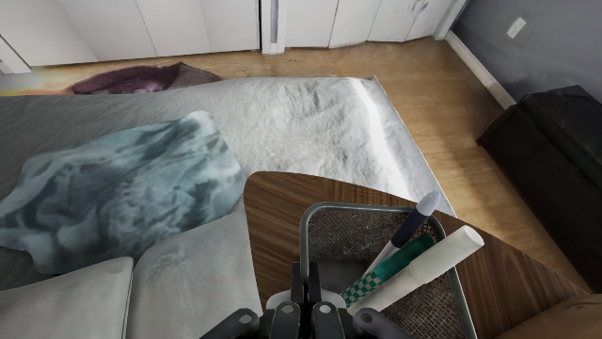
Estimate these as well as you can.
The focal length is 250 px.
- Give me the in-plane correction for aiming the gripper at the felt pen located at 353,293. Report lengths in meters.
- 0.038m right and 0.033m down
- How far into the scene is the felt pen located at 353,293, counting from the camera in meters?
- 0.195m
